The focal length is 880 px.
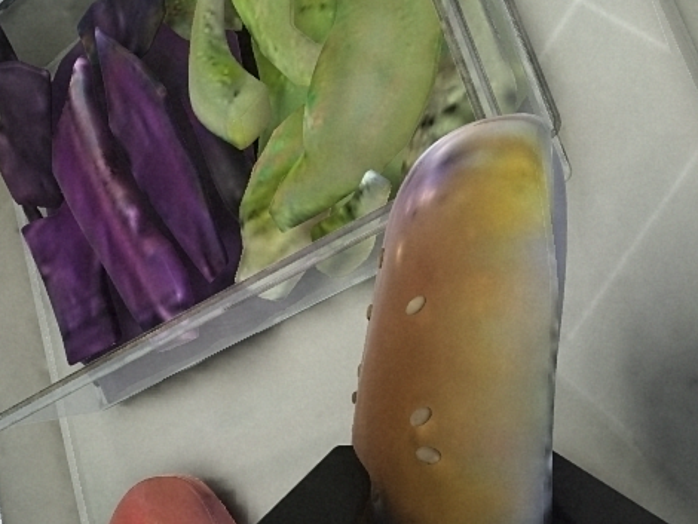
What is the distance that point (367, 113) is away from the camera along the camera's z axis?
7.74 inches

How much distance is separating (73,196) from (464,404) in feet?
0.691

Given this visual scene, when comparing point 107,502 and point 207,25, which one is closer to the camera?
point 207,25

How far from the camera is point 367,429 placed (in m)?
0.096

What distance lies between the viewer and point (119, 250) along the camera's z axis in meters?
0.256

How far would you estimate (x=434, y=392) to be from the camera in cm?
8.6

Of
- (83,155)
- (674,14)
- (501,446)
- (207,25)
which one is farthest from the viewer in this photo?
(83,155)

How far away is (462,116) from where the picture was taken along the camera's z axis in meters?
0.195

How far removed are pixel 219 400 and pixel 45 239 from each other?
76mm

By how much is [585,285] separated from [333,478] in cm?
12.5

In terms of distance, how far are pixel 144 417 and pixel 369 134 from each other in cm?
13.7

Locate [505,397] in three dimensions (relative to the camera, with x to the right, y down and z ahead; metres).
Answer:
(0.015, 0.013, 0.082)

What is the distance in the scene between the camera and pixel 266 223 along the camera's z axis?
230mm

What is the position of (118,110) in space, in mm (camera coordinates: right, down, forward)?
(-67, -44, 262)

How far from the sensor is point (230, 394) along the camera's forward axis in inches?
10.40

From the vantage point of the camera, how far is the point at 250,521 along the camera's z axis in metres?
0.257

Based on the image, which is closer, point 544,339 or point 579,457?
point 544,339
